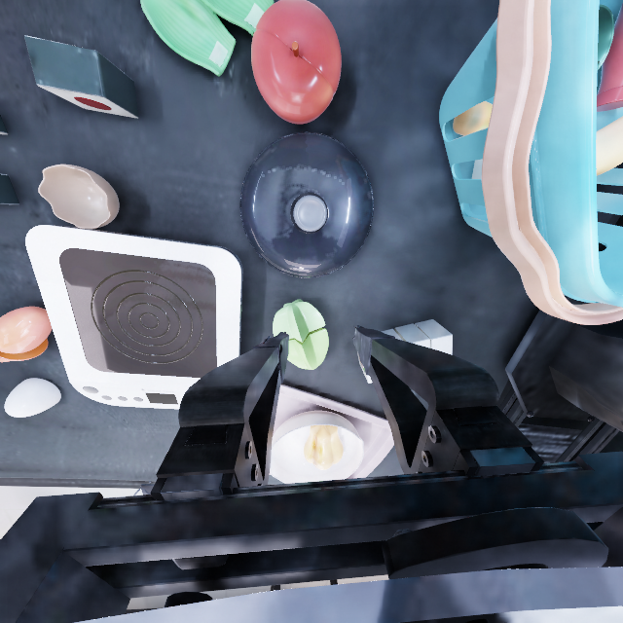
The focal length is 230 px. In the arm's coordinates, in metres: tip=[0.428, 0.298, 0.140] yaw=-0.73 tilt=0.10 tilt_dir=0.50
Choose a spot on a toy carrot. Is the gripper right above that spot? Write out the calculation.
Toy carrot: pixel (12, 356)
Going straight down, the gripper lands at: (309, 286)
Error right in the image ≈ -0.268 m
Error up in the image ≈ -0.038 m
Image right, in the arm's axes = (cos(yaw), sin(yaw)) = (cos(-0.73), sin(-0.73)) = (0.745, -0.667)
Image up, in the arm's axes = (-sin(yaw), cos(yaw)) = (0.667, 0.745)
Move = error right × image right + error up × image up = -0.268 × (0.745, -0.667) + (-0.038) × (0.667, 0.745) = (-0.225, 0.150) m
New position = tip + move = (0.428, 0.298) + (-0.225, 0.150) = (0.203, 0.448) m
Distance to move = √((-0.225)² + 0.150²) = 0.270 m
Lined up (within 0.02 m)? 0.270 ≥ 0.02, so no
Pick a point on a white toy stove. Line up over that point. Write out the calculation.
White toy stove: pixel (133, 289)
Going straight down, the gripper lands at: (309, 286)
Error right in the image ≈ -0.144 m
Error up in the image ≈ 0.017 m
Image right, in the arm's axes = (cos(yaw), sin(yaw)) = (cos(-0.73), sin(-0.73)) = (0.745, -0.667)
Image up, in the arm's axes = (-sin(yaw), cos(yaw)) = (0.667, 0.745)
Move = error right × image right + error up × image up = -0.144 × (0.745, -0.667) + 0.017 × (0.667, 0.745) = (-0.096, 0.109) m
New position = tip + move = (0.428, 0.298) + (-0.096, 0.109) = (0.332, 0.407) m
Distance to move = √((-0.096)² + 0.109²) = 0.145 m
Lined up before moving (within 0.02 m)? 0.145 ≥ 0.02, so no
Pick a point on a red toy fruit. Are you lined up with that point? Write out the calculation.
Red toy fruit: pixel (287, 84)
Going straight down, the gripper lands at: (309, 286)
Error right in the image ≈ -0.009 m
Error up in the image ≈ 0.139 m
Image right, in the arm's axes = (cos(yaw), sin(yaw)) = (cos(-0.73), sin(-0.73)) = (0.745, -0.667)
Image up, in the arm's axes = (-sin(yaw), cos(yaw)) = (0.667, 0.745)
Move = error right × image right + error up × image up = -0.009 × (0.745, -0.667) + 0.139 × (0.667, 0.745) = (0.086, 0.110) m
New position = tip + move = (0.428, 0.298) + (0.086, 0.110) = (0.514, 0.408) m
Distance to move = √(0.086² + 0.110²) = 0.140 m
Lined up (within 0.02 m)? 0.140 ≥ 0.02, so no
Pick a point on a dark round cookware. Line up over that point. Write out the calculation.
Dark round cookware: pixel (288, 212)
Going straight down, the gripper lands at: (309, 286)
Error right in the image ≈ -0.015 m
Error up in the image ≈ 0.069 m
Image right, in the arm's axes = (cos(yaw), sin(yaw)) = (cos(-0.73), sin(-0.73)) = (0.745, -0.667)
Image up, in the arm's axes = (-sin(yaw), cos(yaw)) = (0.667, 0.745)
Move = error right × image right + error up × image up = -0.015 × (0.745, -0.667) + 0.069 × (0.667, 0.745) = (0.035, 0.061) m
New position = tip + move = (0.428, 0.298) + (0.035, 0.061) = (0.463, 0.359) m
Distance to move = √(0.035² + 0.061²) = 0.070 m
Lined up before moving (within 0.02 m)? 0.070 ≥ 0.02, so no
